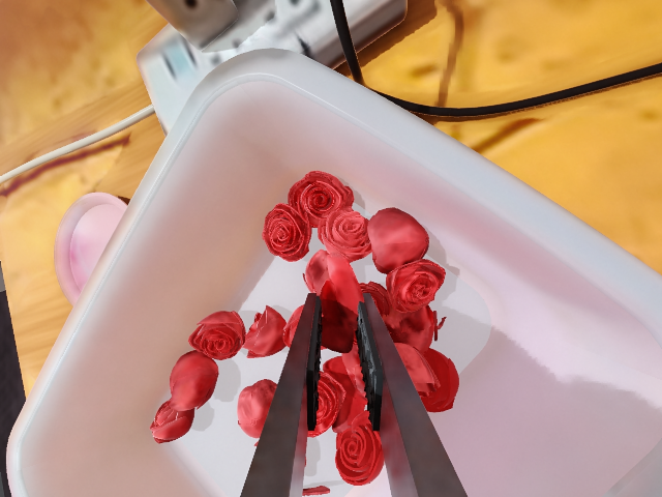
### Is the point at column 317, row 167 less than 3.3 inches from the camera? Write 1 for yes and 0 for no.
0

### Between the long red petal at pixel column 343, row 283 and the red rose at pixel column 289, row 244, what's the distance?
Around 2.0 inches

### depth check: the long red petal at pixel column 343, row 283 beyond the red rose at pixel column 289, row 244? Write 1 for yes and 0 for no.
0

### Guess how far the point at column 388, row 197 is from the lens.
Around 5.2 inches

